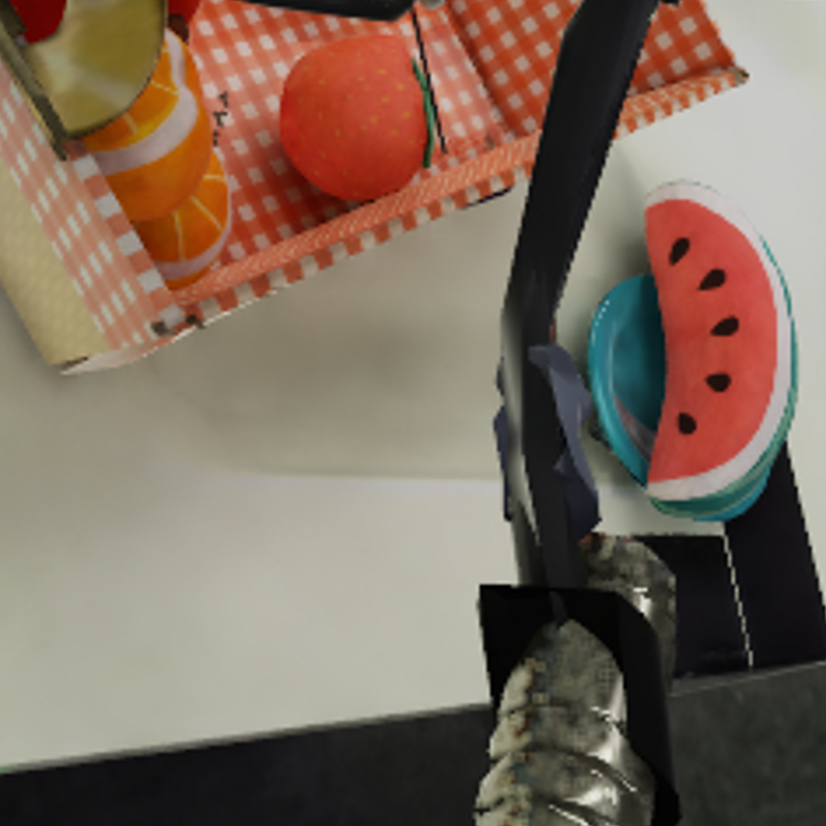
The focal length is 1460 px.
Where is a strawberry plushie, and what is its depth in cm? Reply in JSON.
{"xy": [369, 106], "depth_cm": 45.7}
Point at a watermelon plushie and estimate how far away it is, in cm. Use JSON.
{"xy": [736, 344], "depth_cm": 52.8}
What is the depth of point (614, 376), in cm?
55.3
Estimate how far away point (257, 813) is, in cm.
123.7
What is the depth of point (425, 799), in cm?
134.1
